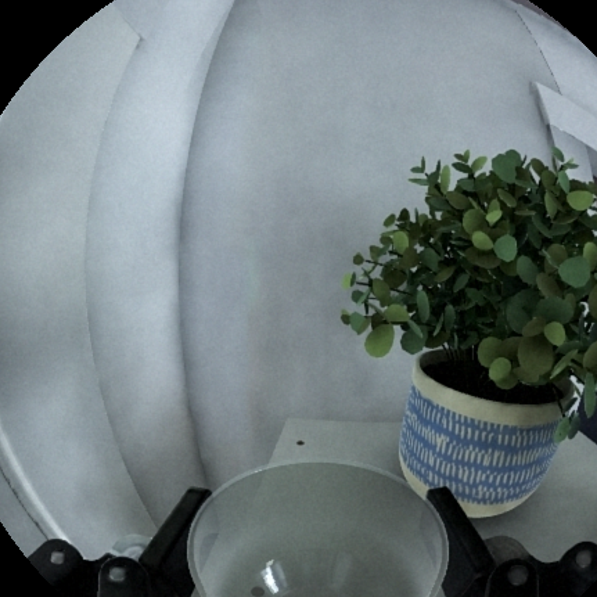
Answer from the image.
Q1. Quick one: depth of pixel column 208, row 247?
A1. The camera is 342 millimetres from pixel column 208, row 247.

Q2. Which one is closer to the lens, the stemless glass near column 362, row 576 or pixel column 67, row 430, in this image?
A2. It's the stemless glass near column 362, row 576.

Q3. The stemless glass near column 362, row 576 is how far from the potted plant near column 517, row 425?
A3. Roughly 121 millimetres.

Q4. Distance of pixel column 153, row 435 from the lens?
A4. About 269 millimetres.

